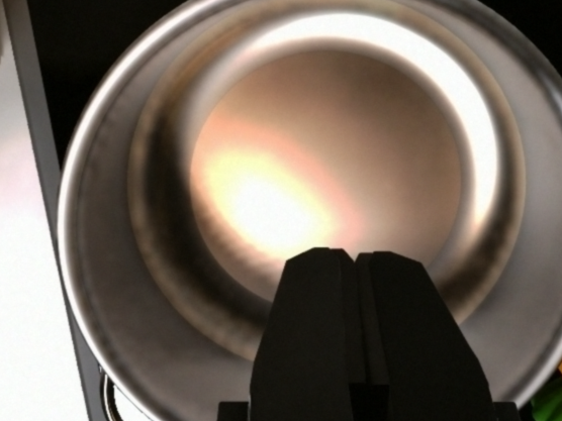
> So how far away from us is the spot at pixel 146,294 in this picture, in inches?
Close to 8.0 in.
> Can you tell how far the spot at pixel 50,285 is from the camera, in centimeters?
Approximately 22.9 cm.
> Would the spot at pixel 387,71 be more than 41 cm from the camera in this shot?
No.
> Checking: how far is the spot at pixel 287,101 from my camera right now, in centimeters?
About 20.5 cm from the camera.
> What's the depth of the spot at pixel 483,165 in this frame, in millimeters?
208 mm or so.
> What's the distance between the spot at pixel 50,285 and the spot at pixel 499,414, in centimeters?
Somewhere around 16.2 cm.
